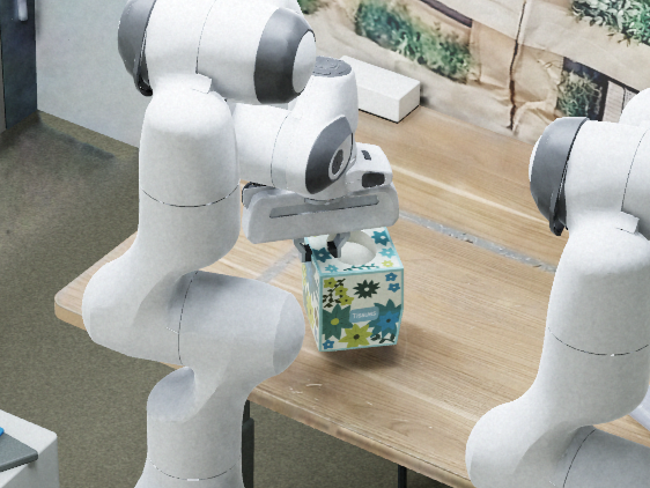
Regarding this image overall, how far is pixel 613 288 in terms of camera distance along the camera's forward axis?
256.2 centimetres

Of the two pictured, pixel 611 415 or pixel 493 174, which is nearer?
pixel 611 415

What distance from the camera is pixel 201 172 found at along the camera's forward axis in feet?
9.126

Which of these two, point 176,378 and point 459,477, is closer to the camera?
point 176,378

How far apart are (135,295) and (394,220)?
0.569 meters

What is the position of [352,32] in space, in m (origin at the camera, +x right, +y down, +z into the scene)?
(0.042, -0.324, 4.030)

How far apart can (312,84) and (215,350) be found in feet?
1.440

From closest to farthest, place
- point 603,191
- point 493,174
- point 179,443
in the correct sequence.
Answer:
1. point 603,191
2. point 179,443
3. point 493,174

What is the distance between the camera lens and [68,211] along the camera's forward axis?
17.363 feet

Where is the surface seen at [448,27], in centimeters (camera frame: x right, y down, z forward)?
(18.3, -32.2, 389.6)

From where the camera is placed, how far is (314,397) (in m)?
3.418

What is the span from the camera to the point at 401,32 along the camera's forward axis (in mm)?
3979

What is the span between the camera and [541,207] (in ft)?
8.657

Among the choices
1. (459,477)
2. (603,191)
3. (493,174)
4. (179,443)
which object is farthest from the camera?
(493,174)

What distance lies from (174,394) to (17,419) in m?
1.327

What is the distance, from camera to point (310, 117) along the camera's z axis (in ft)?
10.419

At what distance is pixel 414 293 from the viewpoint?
361.5 centimetres

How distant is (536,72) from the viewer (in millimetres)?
3846

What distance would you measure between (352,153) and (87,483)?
1.482 m

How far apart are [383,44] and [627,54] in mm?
433

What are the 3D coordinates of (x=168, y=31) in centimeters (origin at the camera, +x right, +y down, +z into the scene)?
(-16.7, -22.7, 279.6)

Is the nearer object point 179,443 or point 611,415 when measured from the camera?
point 611,415

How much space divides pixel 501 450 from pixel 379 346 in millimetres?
804
